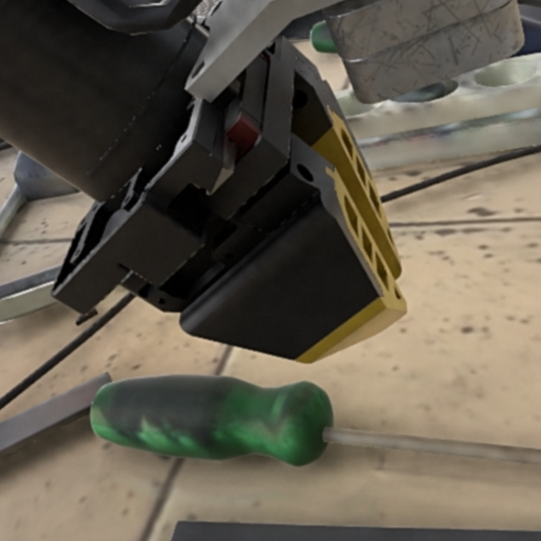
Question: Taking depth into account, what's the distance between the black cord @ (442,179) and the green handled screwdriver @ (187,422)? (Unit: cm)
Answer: ~21.4 cm

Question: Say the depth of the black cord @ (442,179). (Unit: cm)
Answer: ~41.6 cm

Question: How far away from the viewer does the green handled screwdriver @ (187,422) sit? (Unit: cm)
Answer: ~29.0 cm

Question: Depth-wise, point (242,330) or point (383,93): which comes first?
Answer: point (383,93)

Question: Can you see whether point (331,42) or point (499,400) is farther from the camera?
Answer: point (331,42)

